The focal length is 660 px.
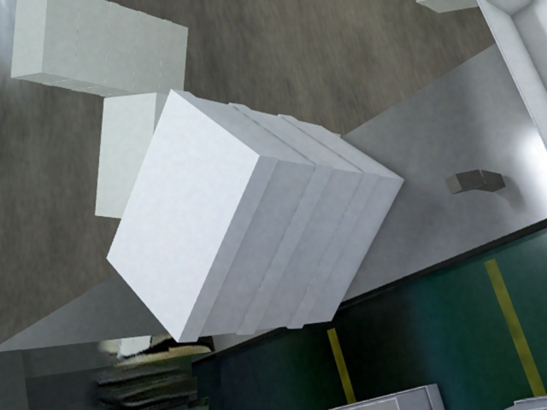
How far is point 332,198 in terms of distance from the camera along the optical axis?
103.8cm

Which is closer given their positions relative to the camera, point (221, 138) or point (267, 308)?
point (221, 138)

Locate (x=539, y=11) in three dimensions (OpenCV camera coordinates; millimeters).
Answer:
(404, -294, 994)

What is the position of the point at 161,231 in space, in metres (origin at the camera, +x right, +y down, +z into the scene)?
(-0.172, 0.040, 1.012)

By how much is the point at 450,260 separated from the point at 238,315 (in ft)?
1.178

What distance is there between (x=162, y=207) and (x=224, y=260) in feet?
0.472

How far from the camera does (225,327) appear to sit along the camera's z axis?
3.386ft

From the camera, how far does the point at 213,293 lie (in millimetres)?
962

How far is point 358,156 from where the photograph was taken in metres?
1.159

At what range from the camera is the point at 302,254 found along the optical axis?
1.063 metres

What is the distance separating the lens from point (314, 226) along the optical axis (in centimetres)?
104.5

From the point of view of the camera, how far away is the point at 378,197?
44.14 inches

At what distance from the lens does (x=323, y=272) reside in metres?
1.126

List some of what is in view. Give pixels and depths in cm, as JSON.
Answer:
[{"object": "stacked white box", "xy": [284, 294], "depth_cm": 109.0}]

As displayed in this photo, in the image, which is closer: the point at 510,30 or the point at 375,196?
the point at 510,30

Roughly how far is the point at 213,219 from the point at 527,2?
583 millimetres

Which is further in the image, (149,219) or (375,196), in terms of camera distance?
(375,196)

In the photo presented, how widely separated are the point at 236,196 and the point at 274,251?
14.8 cm
